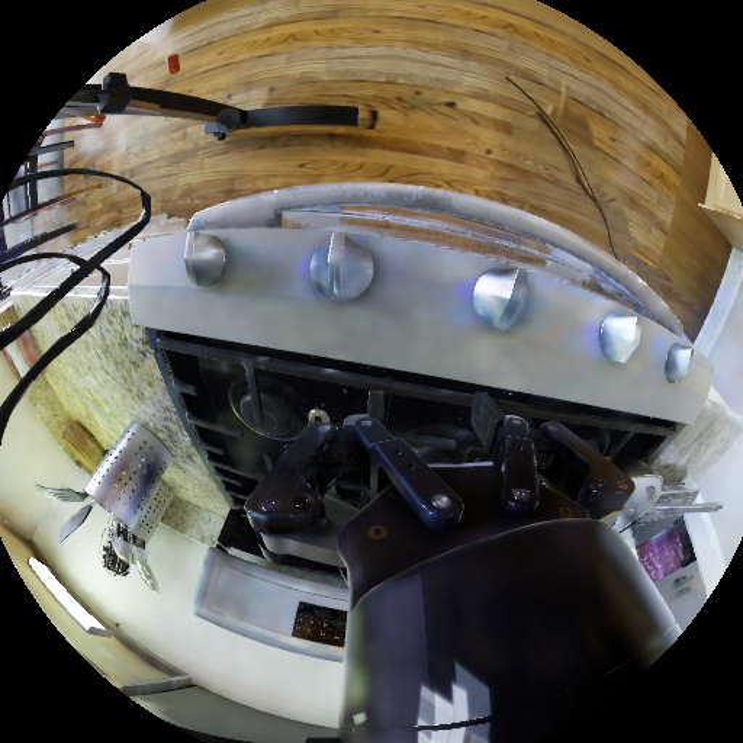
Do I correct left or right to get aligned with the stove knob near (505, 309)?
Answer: right
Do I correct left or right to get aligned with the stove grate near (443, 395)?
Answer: right
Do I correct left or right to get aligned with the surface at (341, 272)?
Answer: left
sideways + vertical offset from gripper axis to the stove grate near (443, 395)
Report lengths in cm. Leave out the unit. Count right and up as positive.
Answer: 2.3, -1.8
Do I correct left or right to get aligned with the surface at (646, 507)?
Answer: right
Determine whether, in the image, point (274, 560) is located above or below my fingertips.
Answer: below
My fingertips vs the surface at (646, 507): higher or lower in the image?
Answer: higher
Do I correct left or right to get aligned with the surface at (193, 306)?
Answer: left
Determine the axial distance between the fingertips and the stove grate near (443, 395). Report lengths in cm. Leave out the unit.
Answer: 5.3
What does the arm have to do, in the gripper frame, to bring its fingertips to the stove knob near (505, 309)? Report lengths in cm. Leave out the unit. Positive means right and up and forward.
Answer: 5.7, 5.8, 2.5
